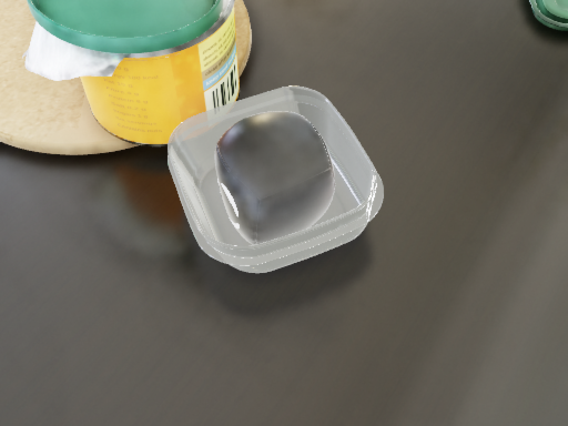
[request] what is distance of pixel (298, 297) to the camera
[reply] 27.4 cm
[request] Please give distance of pixel (9, 67) from pixel (298, 297).
[reply] 21.9 cm
[request] Please compare pixel (383, 101) and pixel (251, 165) and say which is nearer to the camera.
[reply] Pixel (251, 165)
[request] Find the distance between pixel (97, 318) and the camera.
[reply] 26.8 cm
[request] What is the depth value of pixel (9, 67)?
[reply] 34.8 cm
[request] Using depth, how far is pixel (251, 165) from pixel (246, 372)?
[reply] 8.7 cm
[request] What distance is pixel (92, 365) from the camera at?
[reply] 25.5 cm
